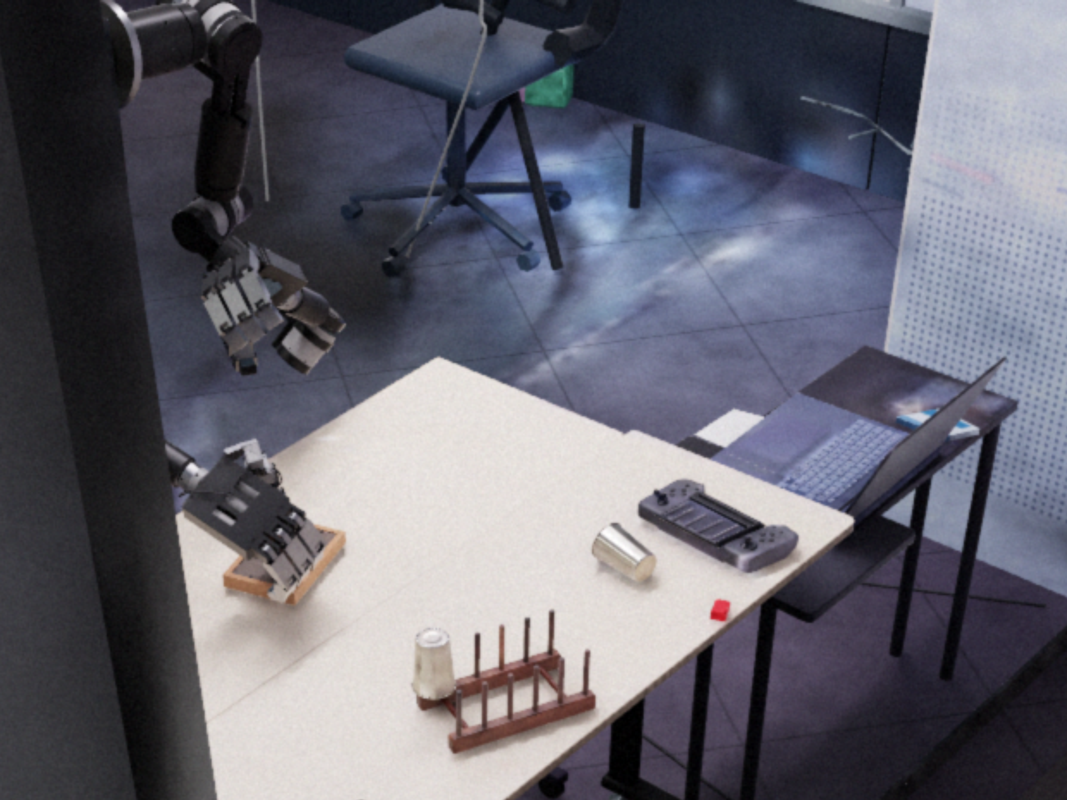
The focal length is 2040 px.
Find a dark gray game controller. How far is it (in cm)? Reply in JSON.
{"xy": [720, 522], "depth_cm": 304.1}
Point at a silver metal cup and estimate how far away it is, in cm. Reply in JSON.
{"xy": [437, 646], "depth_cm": 273.1}
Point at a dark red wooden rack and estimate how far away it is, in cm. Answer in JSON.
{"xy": [501, 726], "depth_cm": 272.5}
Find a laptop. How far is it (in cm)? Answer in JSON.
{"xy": [844, 479], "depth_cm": 340.4}
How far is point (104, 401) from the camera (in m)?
1.799
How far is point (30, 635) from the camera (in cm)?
194.5
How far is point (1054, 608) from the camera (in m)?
4.105
